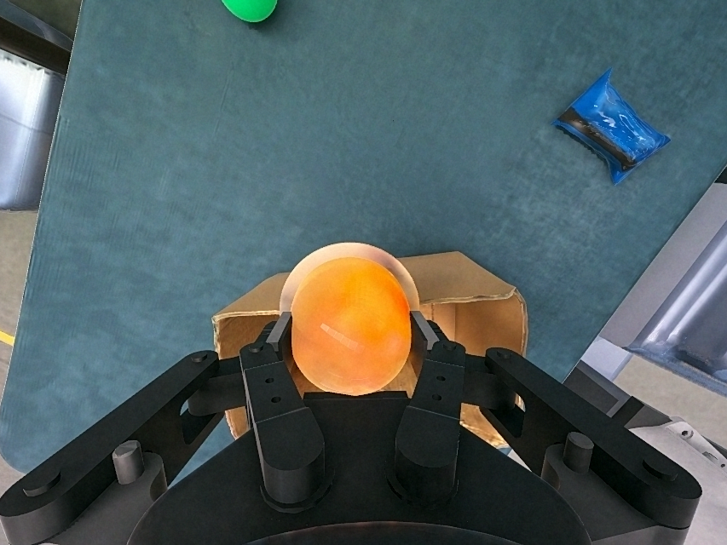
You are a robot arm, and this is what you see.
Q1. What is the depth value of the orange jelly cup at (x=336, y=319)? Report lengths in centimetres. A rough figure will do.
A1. 12 centimetres from the camera.

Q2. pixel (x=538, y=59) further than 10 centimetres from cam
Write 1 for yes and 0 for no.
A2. 1

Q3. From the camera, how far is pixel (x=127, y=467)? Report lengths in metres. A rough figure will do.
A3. Roughly 0.06 metres.

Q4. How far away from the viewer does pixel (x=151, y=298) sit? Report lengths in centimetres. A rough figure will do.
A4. Roughly 38 centimetres.

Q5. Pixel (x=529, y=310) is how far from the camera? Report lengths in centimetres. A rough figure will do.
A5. Its depth is about 38 centimetres.

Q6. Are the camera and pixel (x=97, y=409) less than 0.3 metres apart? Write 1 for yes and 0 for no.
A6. 0

